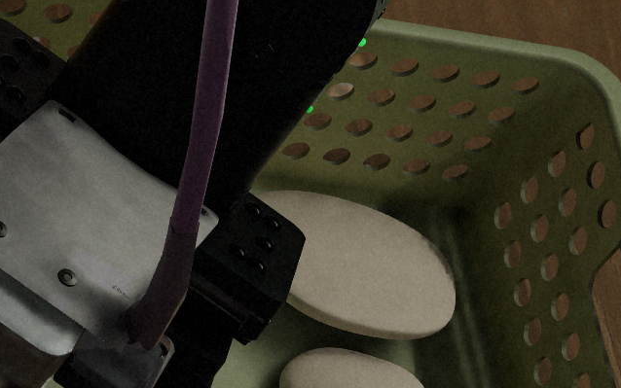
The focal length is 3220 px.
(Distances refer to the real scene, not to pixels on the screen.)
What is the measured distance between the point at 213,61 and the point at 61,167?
94mm

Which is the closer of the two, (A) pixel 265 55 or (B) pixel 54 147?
(A) pixel 265 55

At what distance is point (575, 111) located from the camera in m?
1.025

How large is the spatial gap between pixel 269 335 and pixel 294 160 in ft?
0.199

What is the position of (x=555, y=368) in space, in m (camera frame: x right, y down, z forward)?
(0.077, 0.055, 1.016)

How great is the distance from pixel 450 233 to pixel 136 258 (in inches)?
11.94

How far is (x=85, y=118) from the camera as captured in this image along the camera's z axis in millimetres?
808

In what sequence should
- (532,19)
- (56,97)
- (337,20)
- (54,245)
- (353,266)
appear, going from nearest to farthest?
(337,20) < (54,245) < (56,97) < (353,266) < (532,19)

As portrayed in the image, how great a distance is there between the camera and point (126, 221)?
0.780 metres

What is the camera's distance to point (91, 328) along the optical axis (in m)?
0.753

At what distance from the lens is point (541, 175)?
103.7 cm

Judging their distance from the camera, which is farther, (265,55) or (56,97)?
(56,97)

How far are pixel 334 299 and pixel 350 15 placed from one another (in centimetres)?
28.3

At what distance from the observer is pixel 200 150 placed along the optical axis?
0.712m

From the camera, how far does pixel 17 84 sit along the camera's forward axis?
2.695 ft

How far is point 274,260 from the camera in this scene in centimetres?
83.3

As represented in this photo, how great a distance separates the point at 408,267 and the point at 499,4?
16.1 cm

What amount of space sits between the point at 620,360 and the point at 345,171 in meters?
0.117

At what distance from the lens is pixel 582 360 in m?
1.004

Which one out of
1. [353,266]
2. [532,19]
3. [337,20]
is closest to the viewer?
[337,20]

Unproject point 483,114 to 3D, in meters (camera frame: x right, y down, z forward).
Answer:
(0.055, -0.026, 1.028)

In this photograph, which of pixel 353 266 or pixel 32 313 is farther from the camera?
pixel 353 266

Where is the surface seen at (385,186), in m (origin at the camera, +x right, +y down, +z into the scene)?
(0.025, -0.003, 1.050)
